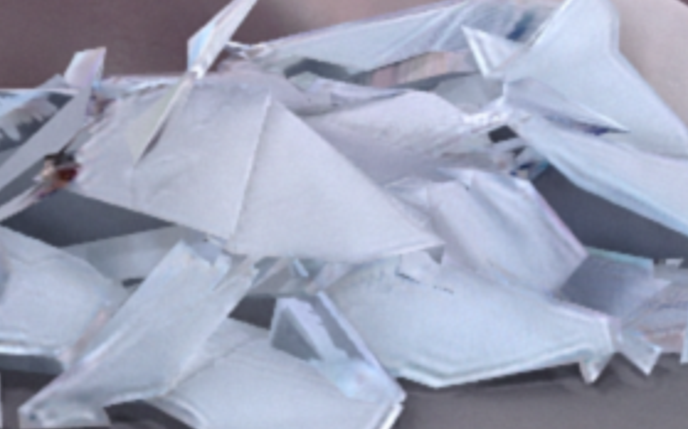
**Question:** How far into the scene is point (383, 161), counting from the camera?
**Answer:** 45.1 centimeters

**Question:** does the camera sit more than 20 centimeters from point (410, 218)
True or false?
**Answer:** true

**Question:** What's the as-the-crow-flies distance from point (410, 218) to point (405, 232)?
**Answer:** 0.4 centimeters

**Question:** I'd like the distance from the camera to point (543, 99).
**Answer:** 46.0 centimeters

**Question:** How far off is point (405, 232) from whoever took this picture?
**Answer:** 43.3 centimeters

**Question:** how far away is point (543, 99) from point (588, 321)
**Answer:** 4.6 centimeters

